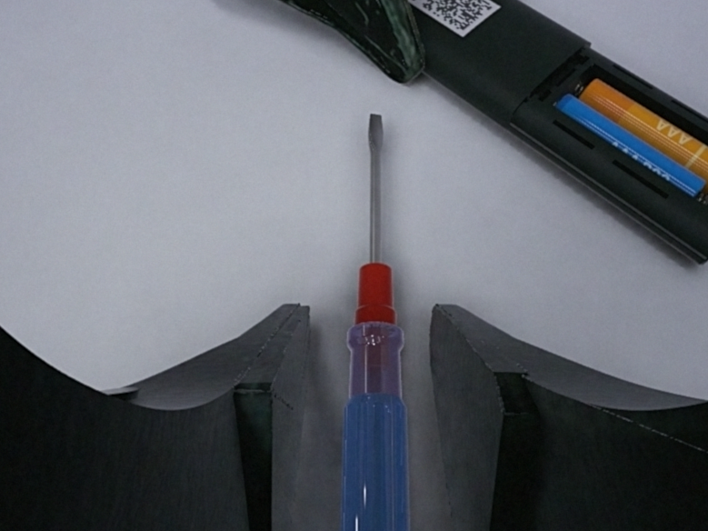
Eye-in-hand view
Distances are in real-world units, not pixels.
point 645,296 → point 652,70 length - 8.1 centimetres
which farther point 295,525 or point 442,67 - point 442,67
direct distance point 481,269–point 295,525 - 7.5 centimetres
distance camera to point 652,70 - 17.8 centimetres
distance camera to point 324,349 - 14.1 centimetres
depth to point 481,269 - 14.9 centimetres
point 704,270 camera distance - 14.8 centimetres
